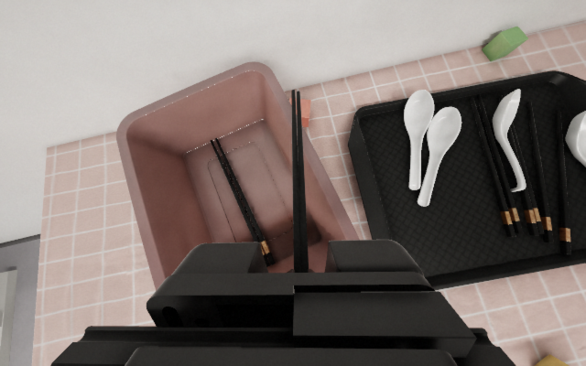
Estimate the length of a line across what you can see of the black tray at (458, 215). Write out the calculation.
True size ≈ 30.9 cm
Opposite edges: (462, 87), (496, 279)
Apparent size = sqrt((496 - 462)^2 + (279 - 87)^2) = 195 px
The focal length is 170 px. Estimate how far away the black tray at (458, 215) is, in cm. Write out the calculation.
Depth = focal length * true size / apparent size = 170 * 30.9 / 195 = 26.9 cm
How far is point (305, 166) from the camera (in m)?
0.22
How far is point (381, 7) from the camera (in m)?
0.22
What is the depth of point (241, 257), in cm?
4.4
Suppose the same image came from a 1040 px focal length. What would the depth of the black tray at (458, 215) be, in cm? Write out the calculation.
Depth = focal length * true size / apparent size = 1040 * 30.9 / 195 = 164.8 cm
